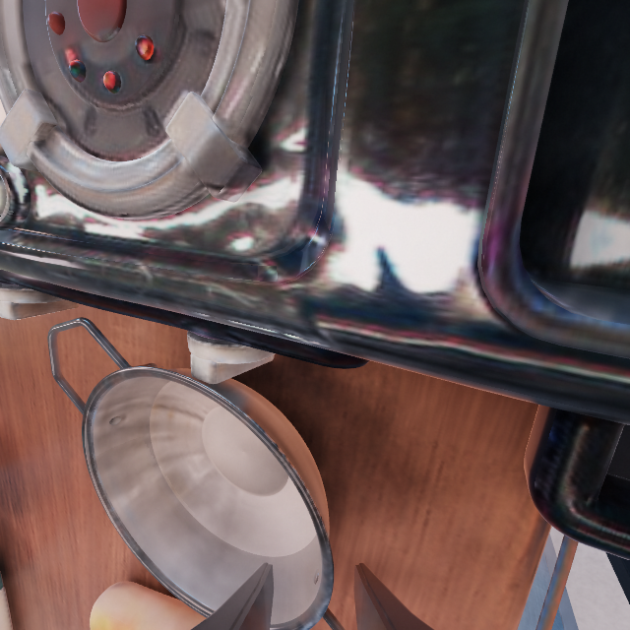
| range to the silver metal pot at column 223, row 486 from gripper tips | 2.2 inches |
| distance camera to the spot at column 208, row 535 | 5.5 inches |
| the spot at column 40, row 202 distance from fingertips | 5.2 inches |
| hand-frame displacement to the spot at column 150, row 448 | left by 2.6 inches; up by 0.3 inches; forward by 1.7 inches |
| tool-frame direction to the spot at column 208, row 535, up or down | down |
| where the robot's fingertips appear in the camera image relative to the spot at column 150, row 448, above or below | below |
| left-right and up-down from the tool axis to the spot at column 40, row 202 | left by 2.9 inches; up by 4.1 inches |
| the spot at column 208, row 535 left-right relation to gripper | left |
